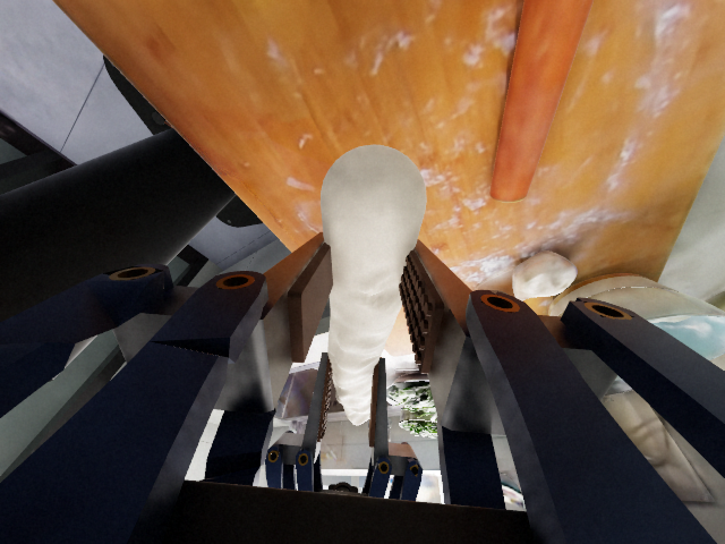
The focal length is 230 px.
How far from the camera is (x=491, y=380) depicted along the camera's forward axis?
0.091 feet

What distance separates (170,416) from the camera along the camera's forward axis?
0.060 feet

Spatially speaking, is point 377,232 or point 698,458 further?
point 698,458

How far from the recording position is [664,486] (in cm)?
1.6

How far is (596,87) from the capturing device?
0.166m

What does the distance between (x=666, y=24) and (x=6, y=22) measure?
64.82 inches

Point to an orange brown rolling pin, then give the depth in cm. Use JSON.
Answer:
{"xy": [537, 94], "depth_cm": 14.6}

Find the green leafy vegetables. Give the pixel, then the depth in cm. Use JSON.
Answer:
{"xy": [417, 427], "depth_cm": 66.6}

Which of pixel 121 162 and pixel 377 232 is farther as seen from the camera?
pixel 121 162

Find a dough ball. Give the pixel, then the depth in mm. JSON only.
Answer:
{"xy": [528, 280], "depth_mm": 270}

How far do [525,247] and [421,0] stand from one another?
24.2 centimetres

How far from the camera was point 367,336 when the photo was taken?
0.395 feet

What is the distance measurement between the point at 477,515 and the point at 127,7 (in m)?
0.292

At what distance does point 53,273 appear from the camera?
8.83 inches

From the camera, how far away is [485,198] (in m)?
0.230

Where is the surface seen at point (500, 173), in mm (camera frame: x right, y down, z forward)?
(114, -81, 189)

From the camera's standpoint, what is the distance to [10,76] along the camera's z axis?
86.4 centimetres

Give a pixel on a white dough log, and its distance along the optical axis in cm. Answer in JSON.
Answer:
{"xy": [368, 239], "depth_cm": 7.3}

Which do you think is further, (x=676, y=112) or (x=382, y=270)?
(x=676, y=112)

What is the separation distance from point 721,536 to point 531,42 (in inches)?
31.50

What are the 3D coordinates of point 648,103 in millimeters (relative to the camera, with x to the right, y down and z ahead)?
(212, -125, 170)
